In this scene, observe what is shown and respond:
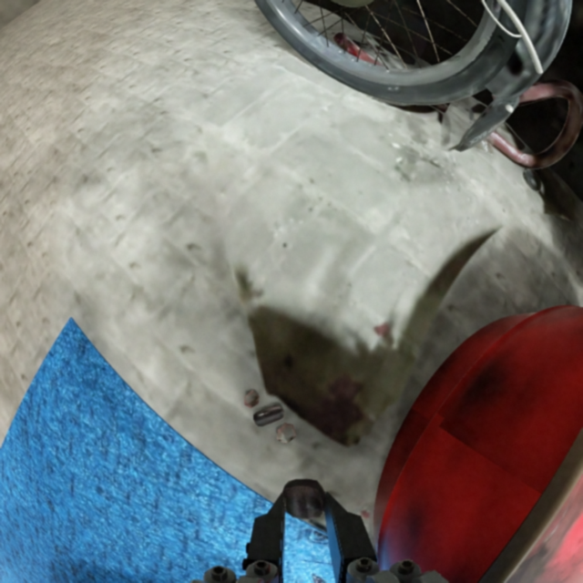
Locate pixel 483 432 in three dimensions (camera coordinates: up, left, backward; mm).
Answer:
(-127, -173, -202)

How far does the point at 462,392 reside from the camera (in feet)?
0.913

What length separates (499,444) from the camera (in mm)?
174

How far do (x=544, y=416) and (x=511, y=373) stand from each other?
8.3cm

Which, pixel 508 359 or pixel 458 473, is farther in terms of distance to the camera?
pixel 508 359

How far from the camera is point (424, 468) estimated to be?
0.813 ft

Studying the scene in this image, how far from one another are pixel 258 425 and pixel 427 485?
0.216m

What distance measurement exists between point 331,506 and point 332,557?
2.5 cm

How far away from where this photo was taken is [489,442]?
0.186 meters

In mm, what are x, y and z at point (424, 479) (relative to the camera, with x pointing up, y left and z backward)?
(-195, -138, -238)

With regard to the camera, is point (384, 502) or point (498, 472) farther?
point (384, 502)

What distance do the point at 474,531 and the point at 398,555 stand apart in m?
0.131

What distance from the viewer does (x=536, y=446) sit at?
0.136m

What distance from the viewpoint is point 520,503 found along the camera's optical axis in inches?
4.51

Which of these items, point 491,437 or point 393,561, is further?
point 393,561

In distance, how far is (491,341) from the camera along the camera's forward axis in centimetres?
31.9

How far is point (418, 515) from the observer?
211 millimetres
